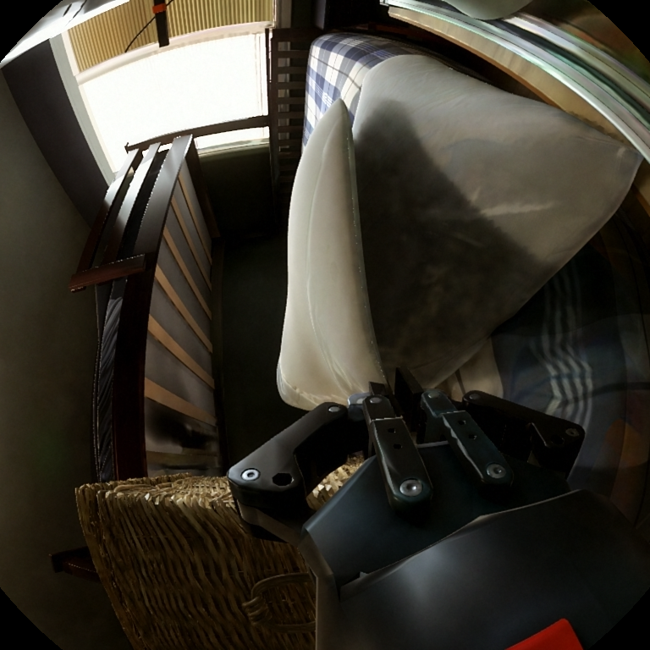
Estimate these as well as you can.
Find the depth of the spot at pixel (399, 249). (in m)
0.271 metres.

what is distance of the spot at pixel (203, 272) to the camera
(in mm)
1809 millimetres.

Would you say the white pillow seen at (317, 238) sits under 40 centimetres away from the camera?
Yes.

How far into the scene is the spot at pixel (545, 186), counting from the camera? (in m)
0.128 metres.

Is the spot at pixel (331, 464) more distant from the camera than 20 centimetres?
No.

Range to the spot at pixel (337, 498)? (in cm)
6.9 centimetres.

